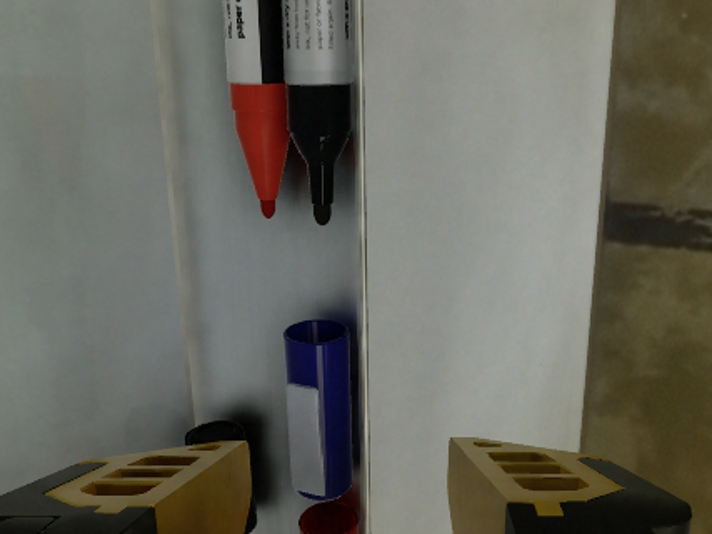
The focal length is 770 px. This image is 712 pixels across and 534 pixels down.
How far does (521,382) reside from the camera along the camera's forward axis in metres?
0.66

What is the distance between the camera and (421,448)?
443 mm

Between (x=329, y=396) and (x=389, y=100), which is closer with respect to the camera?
(x=329, y=396)

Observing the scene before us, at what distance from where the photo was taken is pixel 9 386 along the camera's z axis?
165mm

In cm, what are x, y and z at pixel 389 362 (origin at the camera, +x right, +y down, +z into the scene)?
(1.7, 4.8, 38.4)

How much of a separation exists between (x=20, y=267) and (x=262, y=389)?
0.247ft

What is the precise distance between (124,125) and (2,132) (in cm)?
3.4

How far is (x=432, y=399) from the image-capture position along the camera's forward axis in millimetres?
451

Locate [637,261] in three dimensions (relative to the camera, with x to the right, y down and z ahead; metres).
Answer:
(0.359, -0.007, 0.965)

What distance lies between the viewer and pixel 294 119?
169mm

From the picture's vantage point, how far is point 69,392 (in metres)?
0.18

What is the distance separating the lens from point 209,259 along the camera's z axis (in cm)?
20.9

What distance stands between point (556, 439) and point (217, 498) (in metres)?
0.77

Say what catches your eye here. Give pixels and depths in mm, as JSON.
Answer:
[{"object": "whiteboard marker", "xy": [315, 120], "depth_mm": 167}]

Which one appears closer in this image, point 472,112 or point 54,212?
point 54,212

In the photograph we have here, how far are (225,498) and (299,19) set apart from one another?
0.10m

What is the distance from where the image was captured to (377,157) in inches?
13.45

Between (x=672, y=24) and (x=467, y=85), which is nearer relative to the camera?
(x=467, y=85)
